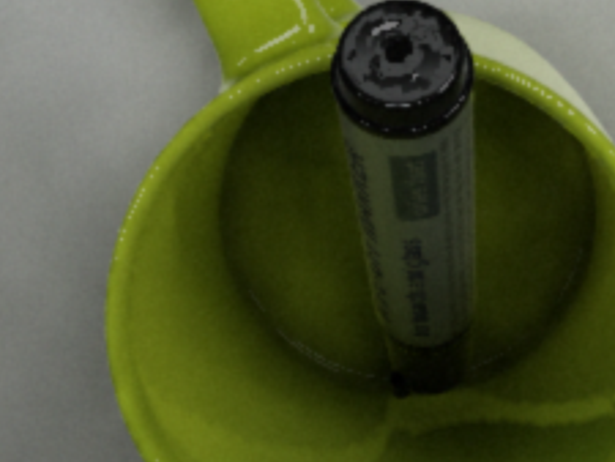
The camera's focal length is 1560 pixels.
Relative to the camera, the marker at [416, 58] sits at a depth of 198 millimetres.
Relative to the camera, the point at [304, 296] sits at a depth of 320 millimetres.
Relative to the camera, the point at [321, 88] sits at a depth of 310 millimetres.
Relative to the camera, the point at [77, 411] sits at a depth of 337 millimetres.
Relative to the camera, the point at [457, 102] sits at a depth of 200 millimetres.
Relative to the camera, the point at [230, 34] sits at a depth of 235 millimetres.
